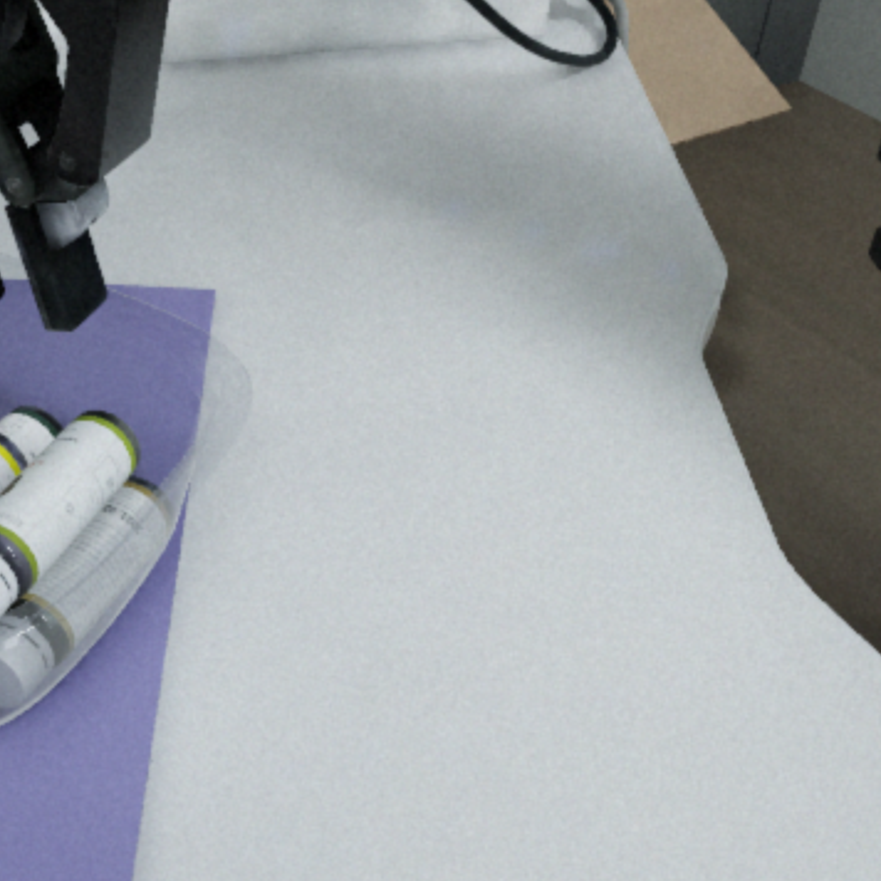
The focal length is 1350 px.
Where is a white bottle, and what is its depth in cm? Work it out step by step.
Pixel: (11, 533)
Edge pixels: (24, 470), (83, 529)
Apparent span = √((83 − 24)² + (529 − 470)²) = 83 px
Physical span ≈ 2.3 cm
Depth = focal length × physical span / apparent span = 1350 × 2.3 / 83 = 37.4 cm
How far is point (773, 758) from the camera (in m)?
0.378
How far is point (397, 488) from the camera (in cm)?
45.9
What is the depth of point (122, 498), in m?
0.400
